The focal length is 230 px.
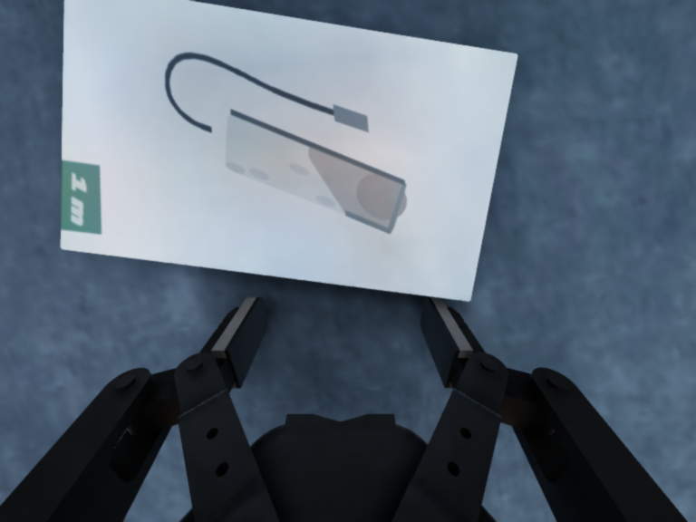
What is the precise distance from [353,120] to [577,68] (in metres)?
0.129

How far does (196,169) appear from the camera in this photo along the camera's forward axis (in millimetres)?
99

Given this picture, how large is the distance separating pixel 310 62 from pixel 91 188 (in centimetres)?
10.9

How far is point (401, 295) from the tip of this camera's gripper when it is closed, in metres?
0.034

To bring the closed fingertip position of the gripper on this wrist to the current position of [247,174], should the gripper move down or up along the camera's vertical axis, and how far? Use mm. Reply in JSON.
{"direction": "up", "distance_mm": 62}

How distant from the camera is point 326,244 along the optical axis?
0.337 ft

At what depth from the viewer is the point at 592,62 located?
0.120 metres

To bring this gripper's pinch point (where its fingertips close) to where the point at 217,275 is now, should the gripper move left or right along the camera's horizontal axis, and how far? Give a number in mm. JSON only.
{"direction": "left", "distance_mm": 72}

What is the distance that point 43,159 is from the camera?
12.1 centimetres

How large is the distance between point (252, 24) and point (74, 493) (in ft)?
0.515

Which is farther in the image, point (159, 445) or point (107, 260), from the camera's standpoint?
point (107, 260)

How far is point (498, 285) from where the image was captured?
131mm

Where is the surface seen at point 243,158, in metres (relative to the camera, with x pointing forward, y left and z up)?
(0.099, 0.046, 0.045)

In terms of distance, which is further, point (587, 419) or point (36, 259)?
point (36, 259)

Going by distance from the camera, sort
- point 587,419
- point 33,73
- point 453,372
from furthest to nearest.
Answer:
point 33,73 → point 453,372 → point 587,419

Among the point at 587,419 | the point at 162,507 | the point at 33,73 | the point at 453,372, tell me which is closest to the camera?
the point at 587,419

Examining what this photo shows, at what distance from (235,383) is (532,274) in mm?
164

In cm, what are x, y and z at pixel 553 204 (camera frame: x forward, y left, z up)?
(12.7, -11.5, 3.2)

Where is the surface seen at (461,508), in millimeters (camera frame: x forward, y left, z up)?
(44, -22, -48)

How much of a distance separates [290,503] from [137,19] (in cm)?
17.4

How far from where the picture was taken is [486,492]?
0.475 feet

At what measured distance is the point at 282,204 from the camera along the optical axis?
0.330 feet

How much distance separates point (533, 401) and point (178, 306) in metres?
0.168

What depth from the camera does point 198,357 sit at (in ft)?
0.260

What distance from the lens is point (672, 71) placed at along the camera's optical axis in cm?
12.1

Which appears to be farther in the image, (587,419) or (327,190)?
(327,190)

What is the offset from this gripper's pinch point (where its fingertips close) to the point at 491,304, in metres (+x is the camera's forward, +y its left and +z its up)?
(0.004, -0.086, -0.001)
